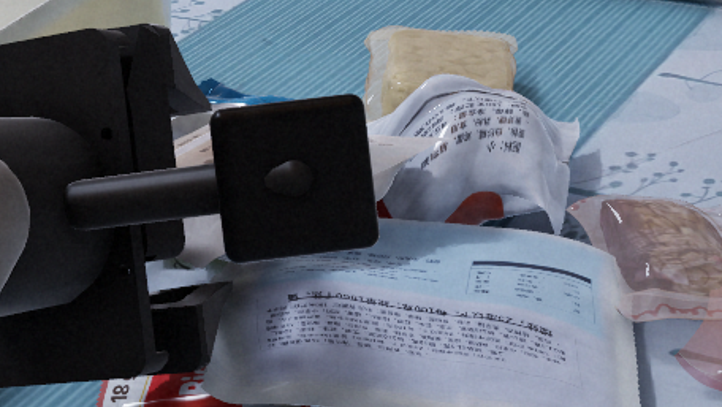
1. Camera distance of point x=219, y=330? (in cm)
54.5 cm
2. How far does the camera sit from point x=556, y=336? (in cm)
54.6 cm
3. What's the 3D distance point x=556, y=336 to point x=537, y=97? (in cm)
24.4 cm
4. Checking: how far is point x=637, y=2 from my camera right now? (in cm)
87.4 cm
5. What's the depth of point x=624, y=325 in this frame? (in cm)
57.3 cm
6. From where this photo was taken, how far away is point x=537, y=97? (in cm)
77.0 cm
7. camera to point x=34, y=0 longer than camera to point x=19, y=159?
Yes
